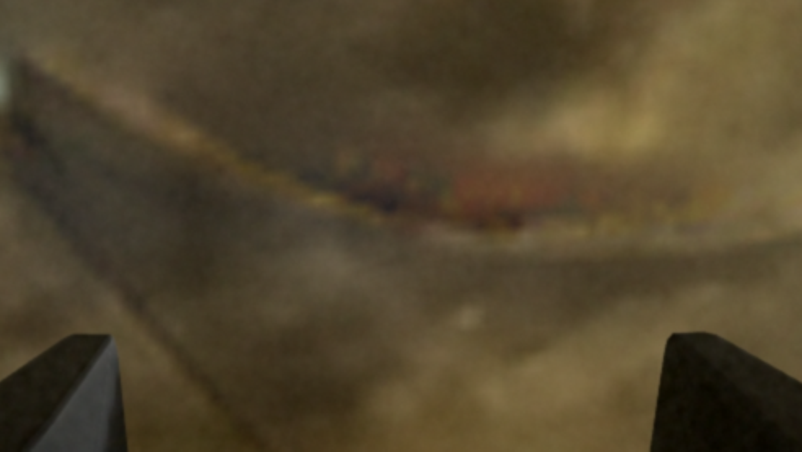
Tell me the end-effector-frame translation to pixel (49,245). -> The fingertips will meet pixel (49,245) after a gripper-frame move of 45 millimeters left, 41 millimeters down and 85 millimeters forward.
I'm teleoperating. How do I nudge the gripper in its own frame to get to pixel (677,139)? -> It's 47 millimeters right, 31 millimeters down and 99 millimeters forward in the gripper's frame.
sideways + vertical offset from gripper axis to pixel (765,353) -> To center pixel (765,353) on the tool axis, the gripper moves 64 millimeters right and 68 millimeters down.
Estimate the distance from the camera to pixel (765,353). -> Roughly 194 millimeters from the viewpoint.
